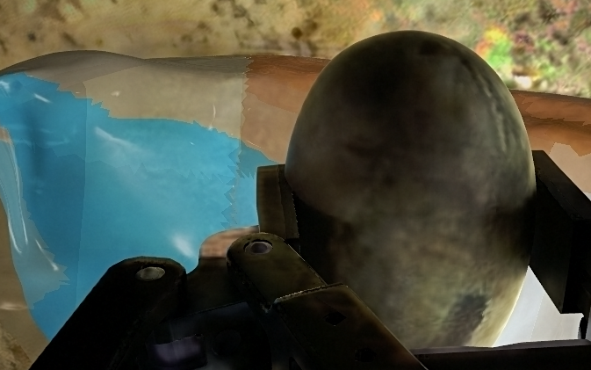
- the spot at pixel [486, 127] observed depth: 13 centimeters
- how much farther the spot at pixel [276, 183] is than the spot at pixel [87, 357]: 6 centimeters
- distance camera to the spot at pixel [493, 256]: 14 centimeters
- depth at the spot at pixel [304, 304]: 10 centimeters
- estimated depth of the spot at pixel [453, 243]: 14 centimeters
